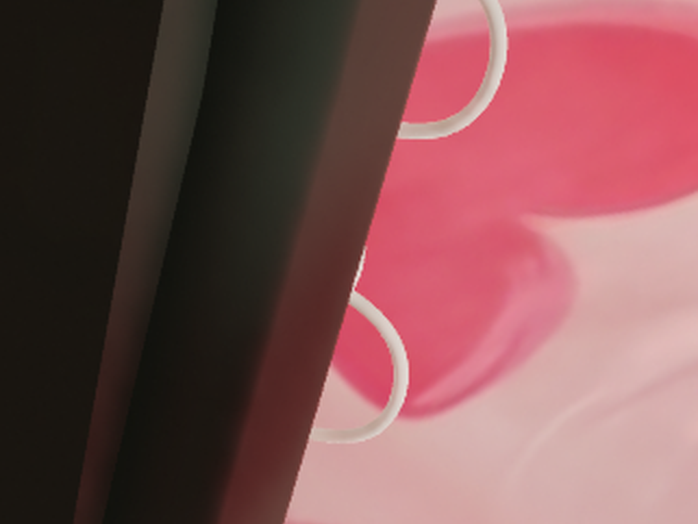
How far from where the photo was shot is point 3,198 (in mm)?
54

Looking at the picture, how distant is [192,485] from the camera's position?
6.0cm

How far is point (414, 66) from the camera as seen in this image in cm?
6.9

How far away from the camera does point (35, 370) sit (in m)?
0.056

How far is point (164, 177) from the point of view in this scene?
5.5 centimetres

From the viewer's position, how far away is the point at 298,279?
6.2 centimetres

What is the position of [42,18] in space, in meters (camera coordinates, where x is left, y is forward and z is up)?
(0.009, 0.051, 0.007)

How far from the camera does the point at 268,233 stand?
0.189 feet

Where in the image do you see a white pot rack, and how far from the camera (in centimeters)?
[457,122], 45.3 centimeters

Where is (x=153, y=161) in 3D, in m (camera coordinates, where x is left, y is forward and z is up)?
(0.006, 0.053, 0.003)

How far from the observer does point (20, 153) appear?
53 millimetres
